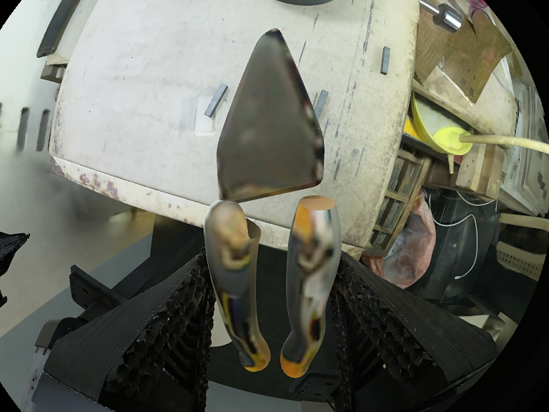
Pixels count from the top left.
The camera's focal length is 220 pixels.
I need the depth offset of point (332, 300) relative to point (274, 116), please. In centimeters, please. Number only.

2.3

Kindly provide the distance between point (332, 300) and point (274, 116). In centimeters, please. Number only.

7.8

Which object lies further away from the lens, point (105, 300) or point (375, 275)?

point (105, 300)

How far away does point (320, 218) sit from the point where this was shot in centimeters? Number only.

7.3

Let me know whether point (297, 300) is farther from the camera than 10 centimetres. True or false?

false

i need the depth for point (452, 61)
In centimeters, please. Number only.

20.5

